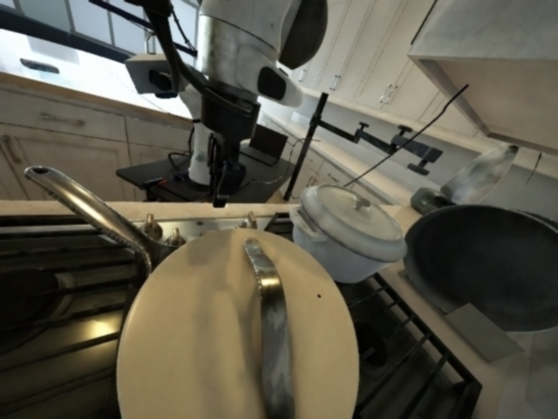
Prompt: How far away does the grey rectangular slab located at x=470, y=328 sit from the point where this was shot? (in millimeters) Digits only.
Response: 415

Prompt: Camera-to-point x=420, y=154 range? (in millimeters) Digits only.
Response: 363

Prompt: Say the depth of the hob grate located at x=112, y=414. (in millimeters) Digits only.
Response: 157

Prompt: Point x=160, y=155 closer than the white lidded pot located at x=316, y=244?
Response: Nope

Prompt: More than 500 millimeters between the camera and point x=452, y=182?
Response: Yep

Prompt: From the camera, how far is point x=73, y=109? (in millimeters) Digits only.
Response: 939

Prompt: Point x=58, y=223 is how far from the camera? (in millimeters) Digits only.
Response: 285

